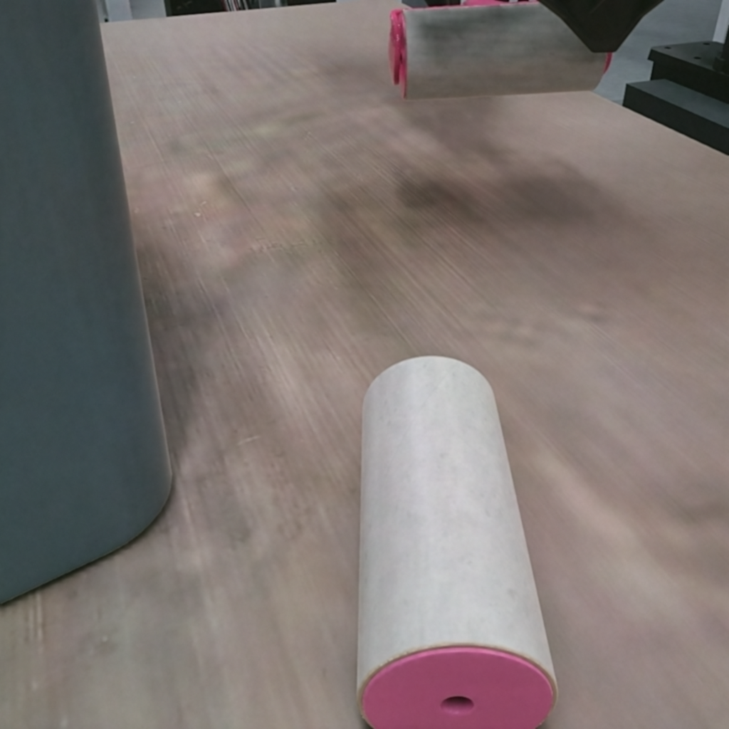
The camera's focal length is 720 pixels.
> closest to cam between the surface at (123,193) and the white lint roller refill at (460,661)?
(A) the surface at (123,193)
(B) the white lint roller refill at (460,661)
B
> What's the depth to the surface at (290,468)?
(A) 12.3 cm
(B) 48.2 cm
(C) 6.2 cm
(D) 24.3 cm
D
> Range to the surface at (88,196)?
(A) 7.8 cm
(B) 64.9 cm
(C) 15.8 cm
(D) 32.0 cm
C
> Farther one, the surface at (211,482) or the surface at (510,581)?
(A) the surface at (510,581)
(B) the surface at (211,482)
B
